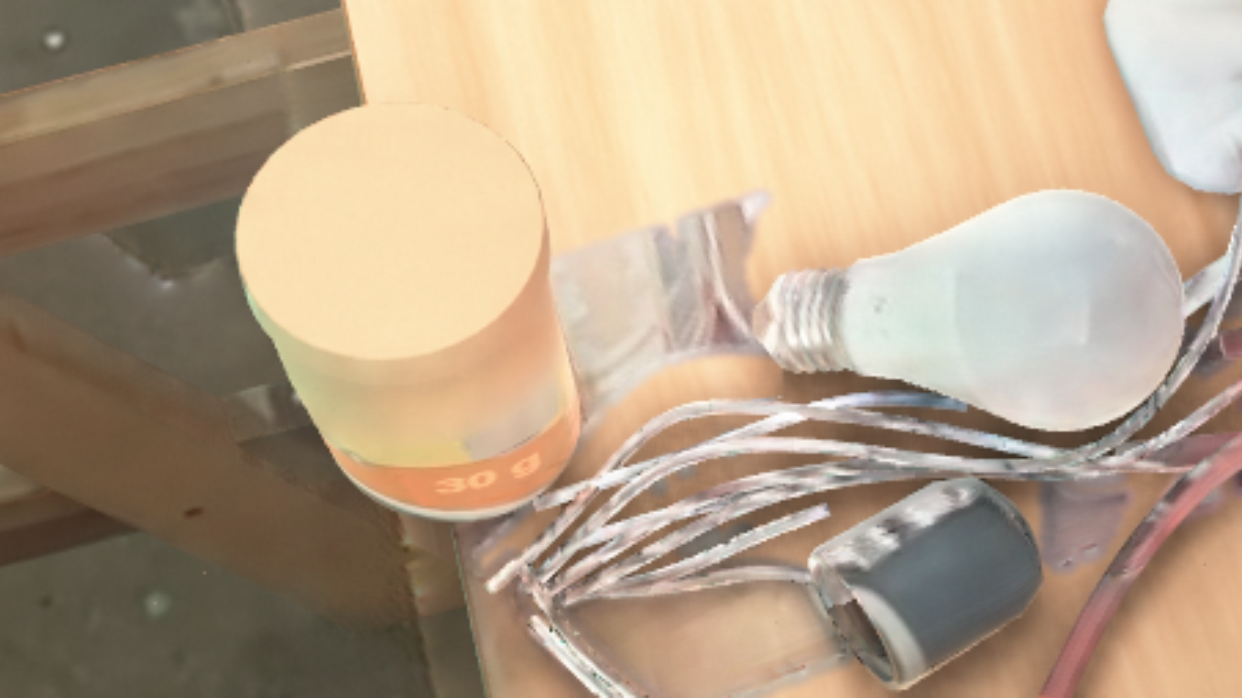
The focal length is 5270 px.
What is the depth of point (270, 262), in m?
1.238
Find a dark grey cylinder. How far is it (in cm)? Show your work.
Location: (960, 542)
Edges: (890, 508), (975, 644)
Size in the image = √((975 - 890)² + (644 - 508)²) = 160 px
Actual size ≈ 3.8 cm
Distance = focal length · actual size / size in the image = 5270 · 3.8 / 160 = 125.2 cm
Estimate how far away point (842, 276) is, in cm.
130.5
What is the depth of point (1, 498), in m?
1.975
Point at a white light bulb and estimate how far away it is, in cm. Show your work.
Location: (1004, 281)
Edges: (943, 231), (1003, 417)
Size in the image = √((1003 - 943)² + (417 - 231)²) = 195 px
Actual size ≈ 4.8 cm
Distance = focal length · actual size / size in the image = 5270 · 4.8 / 195 = 129.7 cm
